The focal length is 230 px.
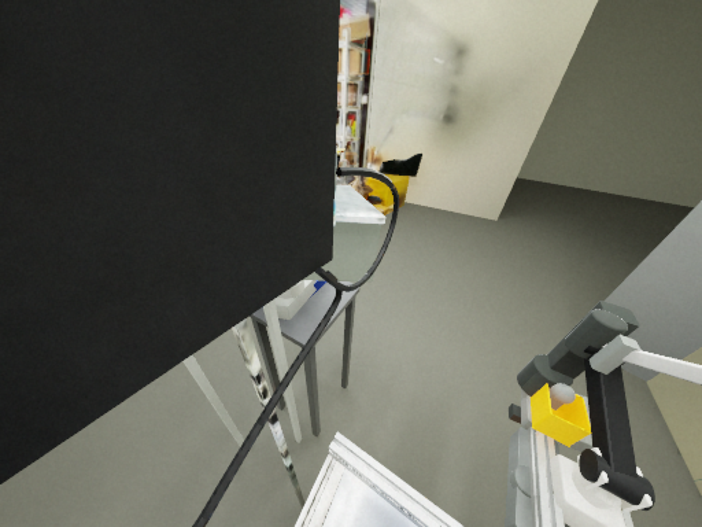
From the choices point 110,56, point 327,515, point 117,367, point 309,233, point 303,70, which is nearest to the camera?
point 110,56

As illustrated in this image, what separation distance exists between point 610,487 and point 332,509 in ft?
1.36

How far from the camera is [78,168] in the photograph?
48 millimetres

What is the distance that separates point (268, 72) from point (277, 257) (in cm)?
6.9

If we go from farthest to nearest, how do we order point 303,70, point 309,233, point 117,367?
1. point 309,233
2. point 303,70
3. point 117,367

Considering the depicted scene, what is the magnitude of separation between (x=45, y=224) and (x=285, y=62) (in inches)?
3.15

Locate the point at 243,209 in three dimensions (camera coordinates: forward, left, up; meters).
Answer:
(0.085, 0.039, 0.020)

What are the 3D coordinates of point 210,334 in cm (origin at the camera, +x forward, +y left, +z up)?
(9.1, 5.5, -2.8)

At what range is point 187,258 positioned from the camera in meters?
0.07

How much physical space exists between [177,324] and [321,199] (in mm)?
83

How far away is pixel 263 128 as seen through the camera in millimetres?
81

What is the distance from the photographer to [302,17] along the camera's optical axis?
0.261 ft

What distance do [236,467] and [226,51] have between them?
17.3cm

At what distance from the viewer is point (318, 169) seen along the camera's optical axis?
11.3cm

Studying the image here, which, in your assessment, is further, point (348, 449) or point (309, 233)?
point (348, 449)

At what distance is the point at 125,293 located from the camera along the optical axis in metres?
0.06

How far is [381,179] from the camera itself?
0.16 meters

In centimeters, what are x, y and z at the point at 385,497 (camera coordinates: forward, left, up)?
(39.8, -6.0, -40.2)

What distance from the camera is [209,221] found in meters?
0.08

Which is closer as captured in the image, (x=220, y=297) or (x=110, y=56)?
(x=110, y=56)

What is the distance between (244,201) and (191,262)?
0.090 ft

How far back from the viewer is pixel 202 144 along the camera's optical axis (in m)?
0.07

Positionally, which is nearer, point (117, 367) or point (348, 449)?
point (117, 367)
